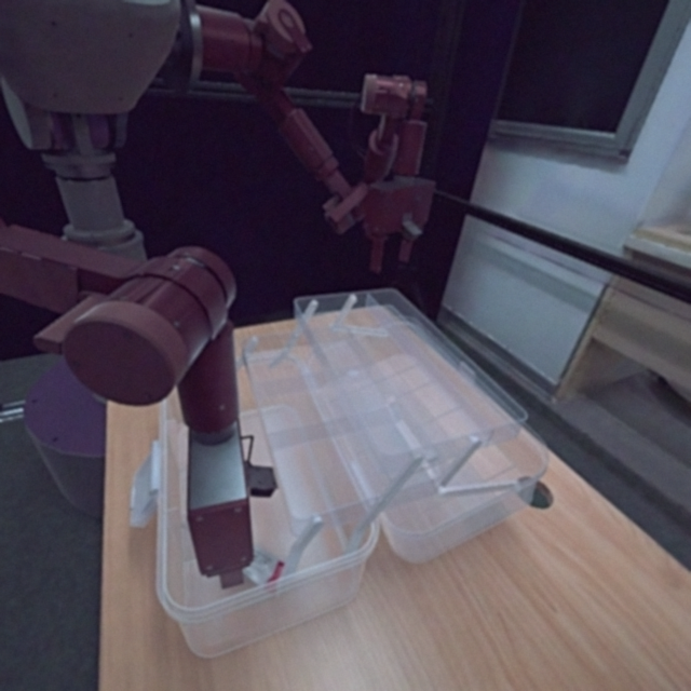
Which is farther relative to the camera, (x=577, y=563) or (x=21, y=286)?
(x=577, y=563)

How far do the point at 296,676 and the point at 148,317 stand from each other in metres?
0.346

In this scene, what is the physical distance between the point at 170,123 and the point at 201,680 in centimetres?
165.6

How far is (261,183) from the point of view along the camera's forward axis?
1633mm

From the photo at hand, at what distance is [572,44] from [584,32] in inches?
1.69

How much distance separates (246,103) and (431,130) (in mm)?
730

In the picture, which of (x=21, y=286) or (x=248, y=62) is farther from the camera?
(x=248, y=62)

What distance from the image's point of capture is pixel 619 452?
1399mm

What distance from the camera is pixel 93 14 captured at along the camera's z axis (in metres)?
0.511

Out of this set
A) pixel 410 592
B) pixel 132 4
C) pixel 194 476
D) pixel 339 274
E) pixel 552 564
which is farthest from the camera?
pixel 339 274

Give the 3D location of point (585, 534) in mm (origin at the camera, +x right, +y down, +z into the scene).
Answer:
(297, 234, 467)

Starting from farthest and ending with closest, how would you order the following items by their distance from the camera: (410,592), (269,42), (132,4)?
(269,42) → (132,4) → (410,592)

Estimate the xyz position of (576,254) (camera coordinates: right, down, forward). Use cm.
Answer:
(66.1, -26.2, 108.2)

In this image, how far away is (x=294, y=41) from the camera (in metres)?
0.756

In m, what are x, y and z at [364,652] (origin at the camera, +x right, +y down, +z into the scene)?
(0.018, 0.286, 0.351)

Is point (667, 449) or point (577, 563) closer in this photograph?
point (577, 563)

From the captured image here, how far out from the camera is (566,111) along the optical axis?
4.418 feet

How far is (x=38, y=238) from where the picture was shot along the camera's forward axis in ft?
0.713

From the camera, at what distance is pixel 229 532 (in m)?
0.289

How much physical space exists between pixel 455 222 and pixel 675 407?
1.250m

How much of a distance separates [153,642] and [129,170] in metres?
1.594

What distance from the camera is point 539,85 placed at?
141.6 cm

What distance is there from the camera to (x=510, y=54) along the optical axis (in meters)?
1.497
